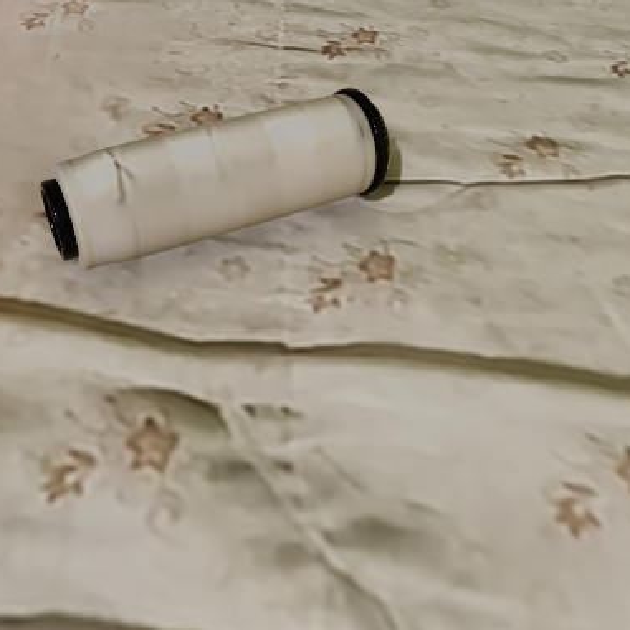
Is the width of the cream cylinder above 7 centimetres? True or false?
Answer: False
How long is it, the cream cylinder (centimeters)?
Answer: 12.2 centimetres
